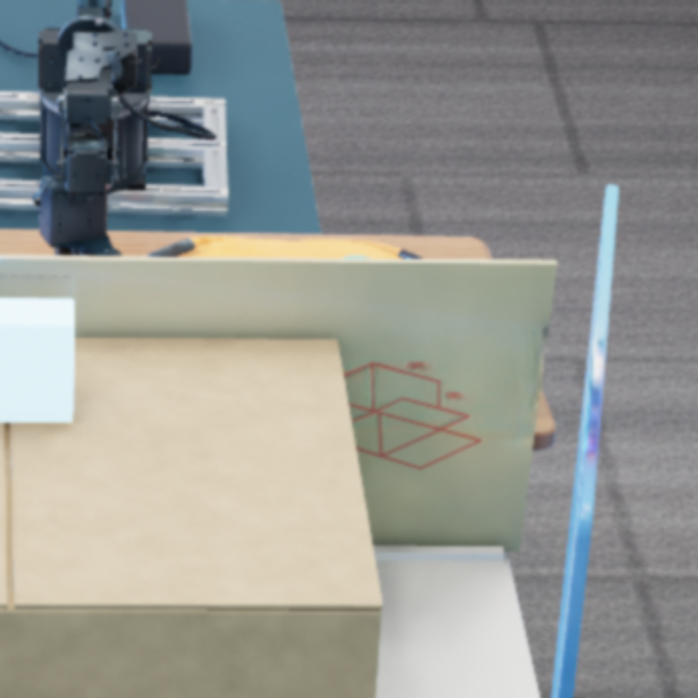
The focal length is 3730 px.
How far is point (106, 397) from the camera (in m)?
2.724
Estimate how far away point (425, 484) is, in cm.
291.0
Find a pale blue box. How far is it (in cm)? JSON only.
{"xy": [13, 365], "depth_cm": 266.2}
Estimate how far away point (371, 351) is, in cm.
282.8
